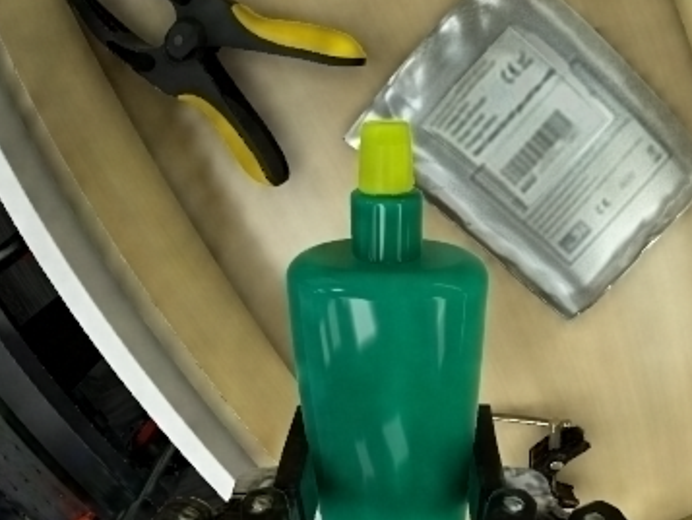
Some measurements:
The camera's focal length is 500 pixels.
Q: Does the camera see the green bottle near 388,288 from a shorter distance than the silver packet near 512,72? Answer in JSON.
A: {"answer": true}
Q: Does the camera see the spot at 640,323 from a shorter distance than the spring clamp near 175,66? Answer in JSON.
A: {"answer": false}
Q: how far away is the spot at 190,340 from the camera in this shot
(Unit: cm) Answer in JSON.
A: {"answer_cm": 26.6}
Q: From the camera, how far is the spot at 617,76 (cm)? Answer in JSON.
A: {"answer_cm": 24.4}
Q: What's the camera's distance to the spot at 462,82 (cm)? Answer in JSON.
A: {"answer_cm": 25.7}
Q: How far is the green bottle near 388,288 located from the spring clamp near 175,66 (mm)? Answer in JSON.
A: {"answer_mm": 219}
